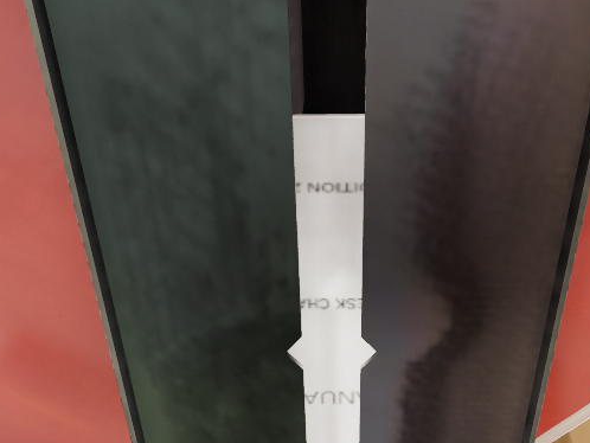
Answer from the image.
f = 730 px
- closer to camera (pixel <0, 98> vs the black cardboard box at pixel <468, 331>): the black cardboard box at pixel <468, 331>
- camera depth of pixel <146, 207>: 14.8 centimeters
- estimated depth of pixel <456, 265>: 15.1 centimeters
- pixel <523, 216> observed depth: 14.3 centimeters
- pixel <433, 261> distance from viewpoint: 15.0 centimeters
